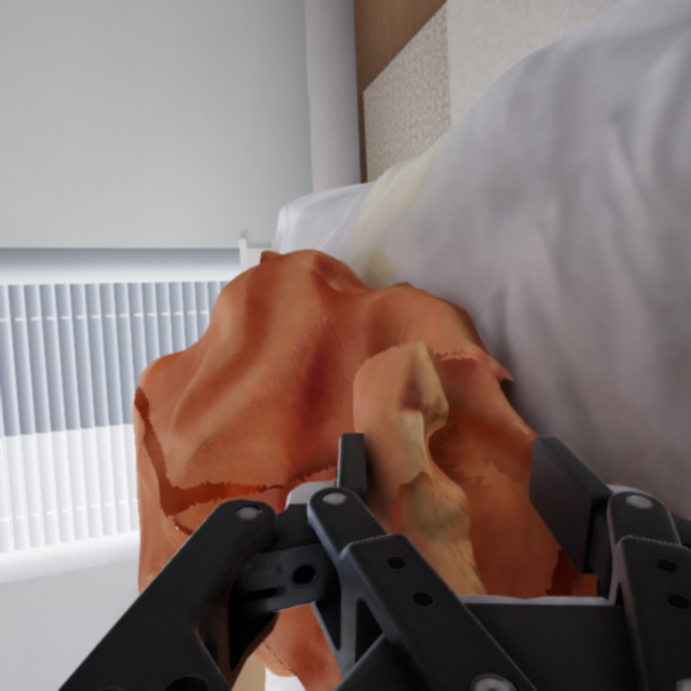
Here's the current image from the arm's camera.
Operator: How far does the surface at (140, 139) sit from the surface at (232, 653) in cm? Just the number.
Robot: 203.7
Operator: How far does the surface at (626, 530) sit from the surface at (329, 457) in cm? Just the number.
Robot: 17.3
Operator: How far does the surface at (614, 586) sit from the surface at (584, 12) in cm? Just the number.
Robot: 122.7
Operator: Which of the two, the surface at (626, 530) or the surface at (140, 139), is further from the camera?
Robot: surface at (140, 139)
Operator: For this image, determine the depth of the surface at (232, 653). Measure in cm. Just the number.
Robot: 10.3
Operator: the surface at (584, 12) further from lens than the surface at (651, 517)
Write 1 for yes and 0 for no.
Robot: 1
